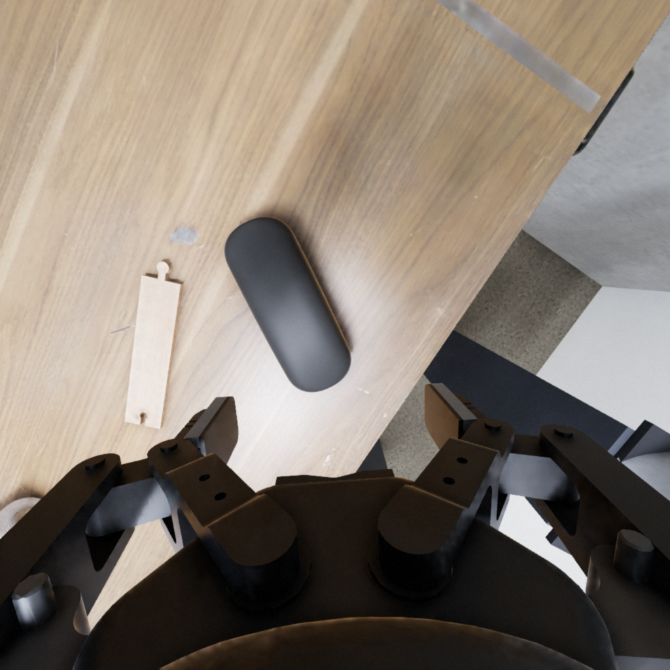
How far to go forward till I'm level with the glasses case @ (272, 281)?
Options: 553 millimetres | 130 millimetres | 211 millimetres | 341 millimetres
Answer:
130 millimetres
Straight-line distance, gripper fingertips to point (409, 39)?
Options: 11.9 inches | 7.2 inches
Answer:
11.9 inches
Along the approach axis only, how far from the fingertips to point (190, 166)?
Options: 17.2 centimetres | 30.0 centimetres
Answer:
17.2 centimetres
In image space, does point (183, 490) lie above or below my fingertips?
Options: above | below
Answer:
below
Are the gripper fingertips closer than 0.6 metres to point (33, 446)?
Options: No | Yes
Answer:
Yes
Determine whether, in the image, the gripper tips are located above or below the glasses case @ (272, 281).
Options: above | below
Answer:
below
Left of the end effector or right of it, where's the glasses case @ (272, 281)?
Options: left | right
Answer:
left
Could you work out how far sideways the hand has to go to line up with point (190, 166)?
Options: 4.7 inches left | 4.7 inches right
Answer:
4.7 inches left
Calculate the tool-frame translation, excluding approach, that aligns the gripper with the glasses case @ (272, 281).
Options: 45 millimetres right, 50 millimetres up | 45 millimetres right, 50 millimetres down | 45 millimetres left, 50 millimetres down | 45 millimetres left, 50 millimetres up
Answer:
45 millimetres left, 50 millimetres up
